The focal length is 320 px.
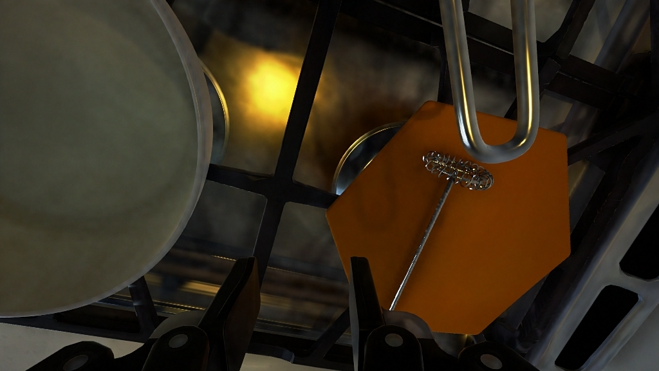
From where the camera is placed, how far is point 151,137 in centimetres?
18.6

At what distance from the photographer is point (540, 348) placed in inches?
11.22

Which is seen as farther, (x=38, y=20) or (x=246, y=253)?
(x=246, y=253)

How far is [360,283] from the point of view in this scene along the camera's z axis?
3.77 inches

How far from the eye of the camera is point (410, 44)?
26.6cm

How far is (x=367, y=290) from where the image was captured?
92 millimetres

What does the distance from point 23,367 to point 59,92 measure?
0.27m

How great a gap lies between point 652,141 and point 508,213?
119 millimetres

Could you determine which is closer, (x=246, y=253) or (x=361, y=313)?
(x=361, y=313)

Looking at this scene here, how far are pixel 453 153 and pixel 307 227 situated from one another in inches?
5.98

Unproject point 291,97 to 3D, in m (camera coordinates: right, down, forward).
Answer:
(-0.031, -0.073, 0.268)

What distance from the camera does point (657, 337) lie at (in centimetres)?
27.6

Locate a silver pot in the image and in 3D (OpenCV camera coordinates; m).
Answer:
(524, 111), at (0.057, -0.022, 0.094)

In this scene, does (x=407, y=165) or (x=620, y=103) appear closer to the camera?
(x=407, y=165)

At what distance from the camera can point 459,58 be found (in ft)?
0.29

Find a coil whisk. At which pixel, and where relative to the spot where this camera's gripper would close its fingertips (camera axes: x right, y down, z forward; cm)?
(477, 177), offset (9.4, -4.0, 6.6)

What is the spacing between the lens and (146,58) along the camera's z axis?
17.3cm

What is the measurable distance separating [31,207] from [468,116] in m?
0.24

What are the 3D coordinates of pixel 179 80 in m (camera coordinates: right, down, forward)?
(-0.083, -0.058, 0.178)
